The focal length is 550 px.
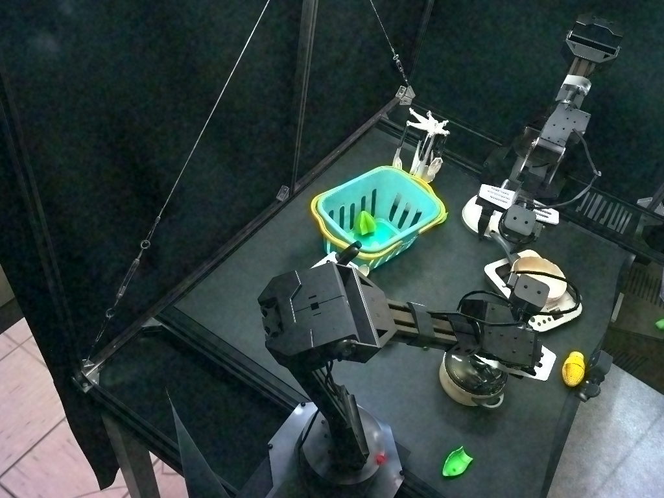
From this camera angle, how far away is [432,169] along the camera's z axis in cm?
129.5

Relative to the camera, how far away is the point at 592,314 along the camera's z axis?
47.11 inches

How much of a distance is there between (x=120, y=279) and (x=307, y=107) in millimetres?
537

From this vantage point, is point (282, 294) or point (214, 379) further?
point (214, 379)

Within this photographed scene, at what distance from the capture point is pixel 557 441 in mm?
983

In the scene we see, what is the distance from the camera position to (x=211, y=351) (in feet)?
3.22

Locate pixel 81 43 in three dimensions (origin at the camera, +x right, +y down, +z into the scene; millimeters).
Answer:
(-281, -231, 619)

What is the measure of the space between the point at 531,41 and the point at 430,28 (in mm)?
270

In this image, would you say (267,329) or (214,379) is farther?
(214,379)

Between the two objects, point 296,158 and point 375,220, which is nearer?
point 296,158

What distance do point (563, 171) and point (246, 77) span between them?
37.22 inches

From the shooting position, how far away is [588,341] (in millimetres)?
1145

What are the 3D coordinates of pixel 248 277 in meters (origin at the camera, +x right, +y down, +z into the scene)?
(-0.171, 0.059, 1.129)

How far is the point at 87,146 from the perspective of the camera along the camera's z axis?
0.70 meters

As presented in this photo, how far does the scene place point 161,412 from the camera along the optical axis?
91.4 cm

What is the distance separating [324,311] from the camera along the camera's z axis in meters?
0.52

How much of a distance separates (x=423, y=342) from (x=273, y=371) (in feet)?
1.53
